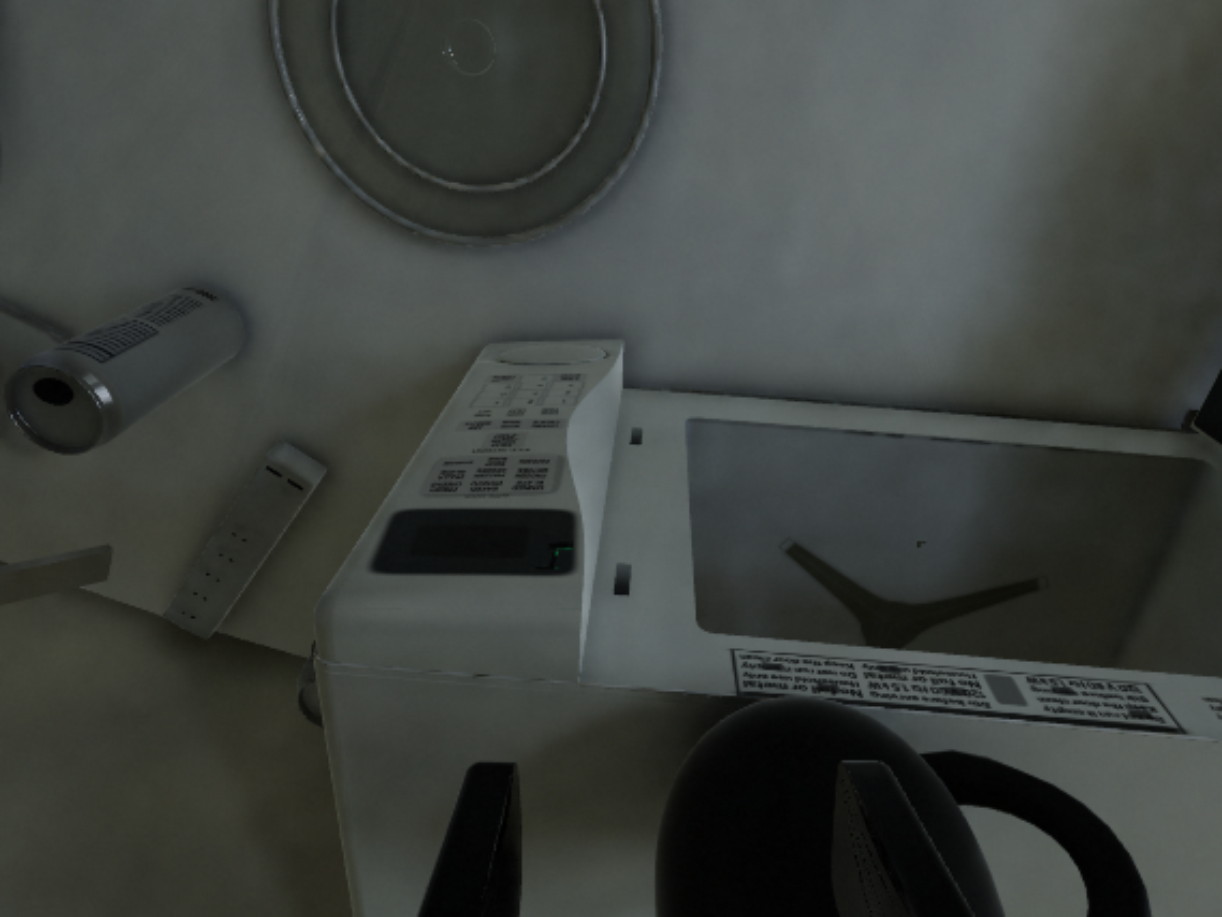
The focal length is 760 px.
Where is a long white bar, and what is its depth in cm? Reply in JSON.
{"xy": [250, 535], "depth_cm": 60.2}
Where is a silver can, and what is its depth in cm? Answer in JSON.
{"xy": [136, 366], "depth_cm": 43.8}
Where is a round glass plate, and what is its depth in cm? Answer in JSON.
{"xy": [447, 41], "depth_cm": 45.2}
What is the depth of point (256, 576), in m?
0.655
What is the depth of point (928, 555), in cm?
54.9
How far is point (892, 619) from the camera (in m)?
0.576
